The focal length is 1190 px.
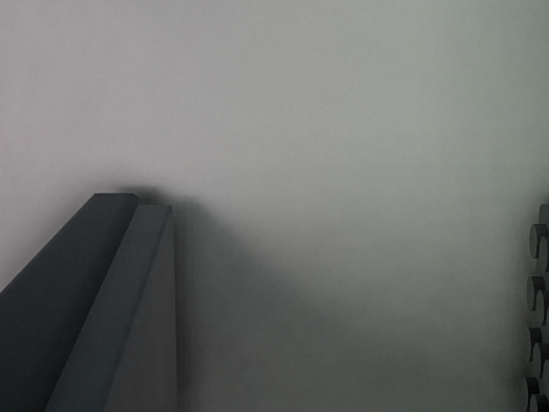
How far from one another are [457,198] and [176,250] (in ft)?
0.089

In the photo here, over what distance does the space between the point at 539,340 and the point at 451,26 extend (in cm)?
3.1

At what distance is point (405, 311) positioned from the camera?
11.4 cm

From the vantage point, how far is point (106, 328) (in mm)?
74

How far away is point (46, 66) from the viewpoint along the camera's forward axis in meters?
0.114

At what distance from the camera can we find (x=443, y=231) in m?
0.114

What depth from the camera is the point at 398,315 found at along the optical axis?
0.114m

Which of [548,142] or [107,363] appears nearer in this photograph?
[107,363]

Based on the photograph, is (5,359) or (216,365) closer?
(5,359)

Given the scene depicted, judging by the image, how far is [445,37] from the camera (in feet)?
0.375

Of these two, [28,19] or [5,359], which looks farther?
[28,19]

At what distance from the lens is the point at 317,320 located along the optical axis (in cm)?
11.4

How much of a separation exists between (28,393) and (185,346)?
0.169 feet

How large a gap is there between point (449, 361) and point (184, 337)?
1.00 inches

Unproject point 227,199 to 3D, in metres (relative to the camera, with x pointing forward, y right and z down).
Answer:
(0.114, -0.005, -0.001)

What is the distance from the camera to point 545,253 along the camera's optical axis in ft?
0.329

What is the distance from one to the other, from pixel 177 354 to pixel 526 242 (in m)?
0.035

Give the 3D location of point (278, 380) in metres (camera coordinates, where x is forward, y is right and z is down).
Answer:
(0.113, 0.000, 0.017)

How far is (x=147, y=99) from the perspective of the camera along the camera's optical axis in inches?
4.50

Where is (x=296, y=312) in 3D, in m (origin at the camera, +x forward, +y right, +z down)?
(0.114, 0.002, 0.010)
